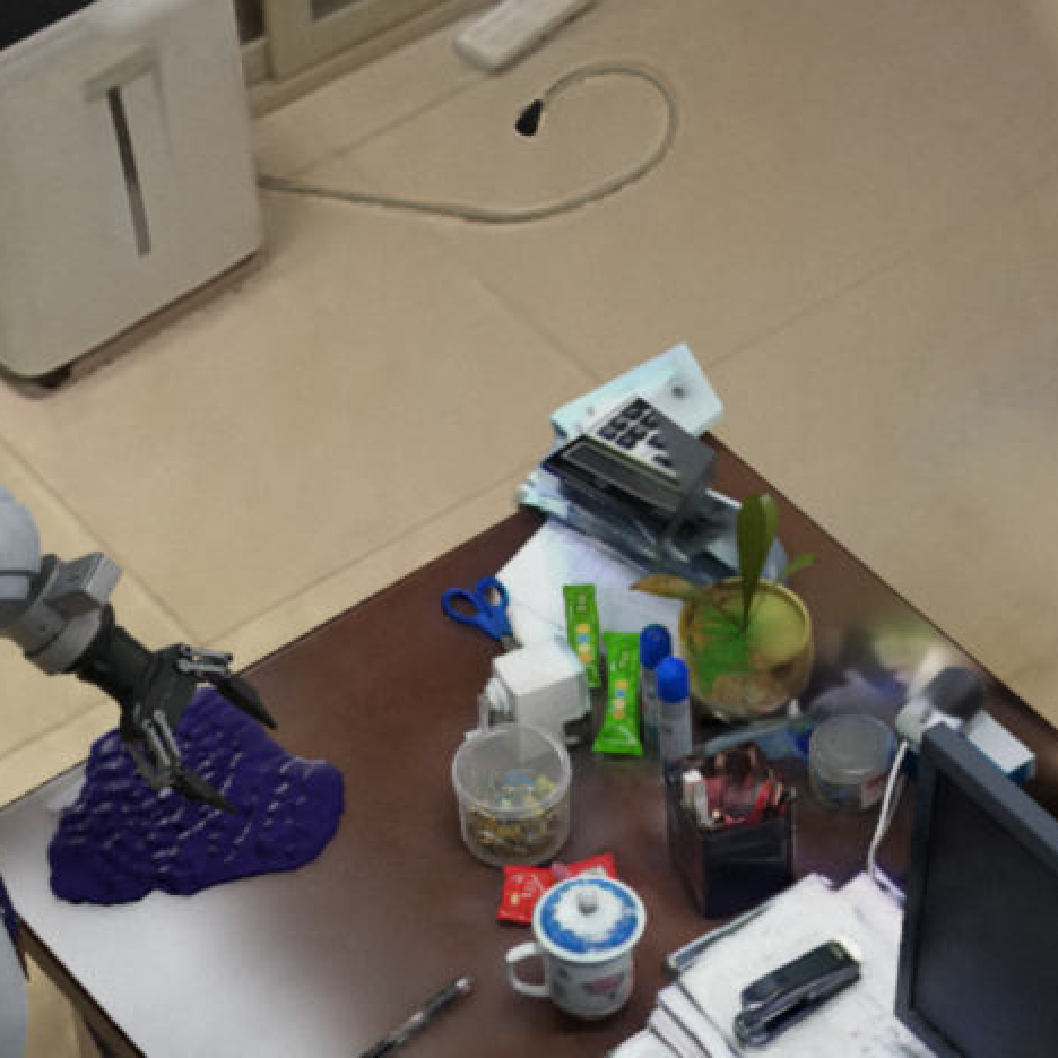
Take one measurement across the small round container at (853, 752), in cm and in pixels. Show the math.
True size ≈ 8.5 cm
Opposite edges: (853, 714), (853, 816)
Size in pixels = 816 - 714 = 102 px
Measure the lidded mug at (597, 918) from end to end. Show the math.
True size ≈ 8.7 cm
Opposite edges: (534, 918), (643, 918)
Size in pixels = 643 - 534 = 109 px
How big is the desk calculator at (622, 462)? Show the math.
True size ≈ 12.3 cm
Opposite edges: (581, 432), (689, 511)
Size in pixels = √((689 - 581)² + (511 - 432)²) = 134 px
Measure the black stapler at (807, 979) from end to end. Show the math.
True size ≈ 11.9 cm
Opposite edges: (732, 1030), (857, 947)
Size in pixels = √((857 - 732)² + (1030 - 947)²) = 150 px
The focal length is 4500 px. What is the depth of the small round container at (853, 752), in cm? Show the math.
Distance = focal length × true size / size in pixels = 4500 × 8.5 / 102 = 375.0 cm
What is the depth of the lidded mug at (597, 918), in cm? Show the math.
Distance = focal length × true size / size in pixels = 4500 × 8.7 / 109 = 359.2 cm
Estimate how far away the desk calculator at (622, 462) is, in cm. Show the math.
Distance = focal length × true size / size in pixels = 4500 × 12.3 / 134 = 413.1 cm
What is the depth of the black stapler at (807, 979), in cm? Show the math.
Distance = focal length × true size / size in pixels = 4500 × 11.9 / 150 = 357.0 cm
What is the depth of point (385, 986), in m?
3.667
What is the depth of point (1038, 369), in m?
5.246
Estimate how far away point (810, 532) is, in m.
4.014
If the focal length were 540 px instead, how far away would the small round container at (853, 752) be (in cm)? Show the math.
Distance = focal length × true size / size in pixels = 540 × 8.5 / 102 = 45.0 cm
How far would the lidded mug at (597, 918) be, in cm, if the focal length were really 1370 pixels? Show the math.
Distance = focal length × true size / size in pixels = 1370 × 8.7 / 109 = 109.3 cm
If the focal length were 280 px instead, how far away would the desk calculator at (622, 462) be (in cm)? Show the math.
Distance = focal length × true size / size in pixels = 280 × 12.3 / 134 = 25.7 cm
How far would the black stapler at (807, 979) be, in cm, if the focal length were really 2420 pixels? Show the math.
Distance = focal length × true size / size in pixels = 2420 × 11.9 / 150 = 192.0 cm
